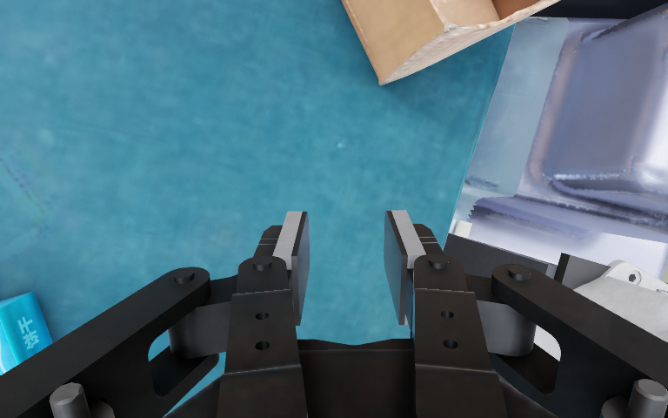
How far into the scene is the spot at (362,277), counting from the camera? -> 43.6 centimeters
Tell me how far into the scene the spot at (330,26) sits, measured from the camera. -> 41.5 centimeters
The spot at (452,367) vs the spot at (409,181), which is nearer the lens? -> the spot at (452,367)
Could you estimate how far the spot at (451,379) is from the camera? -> 6.8 centimeters
